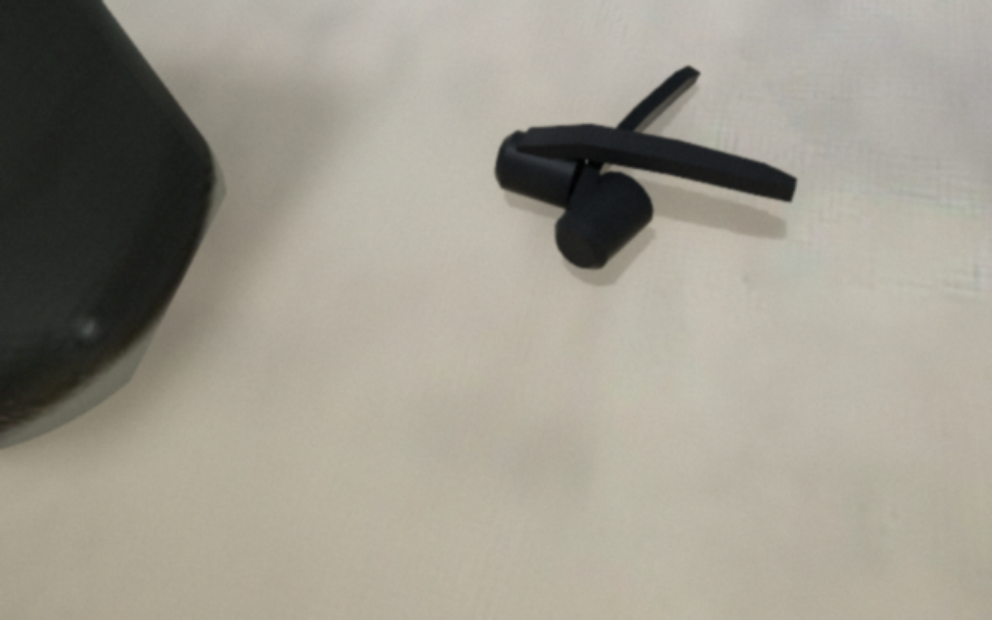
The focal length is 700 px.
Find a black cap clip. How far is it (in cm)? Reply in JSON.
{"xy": [617, 217], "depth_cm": 11.2}
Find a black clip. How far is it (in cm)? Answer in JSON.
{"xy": [530, 160], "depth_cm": 11.9}
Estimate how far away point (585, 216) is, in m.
0.111
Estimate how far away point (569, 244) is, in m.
0.114
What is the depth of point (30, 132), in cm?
9.3
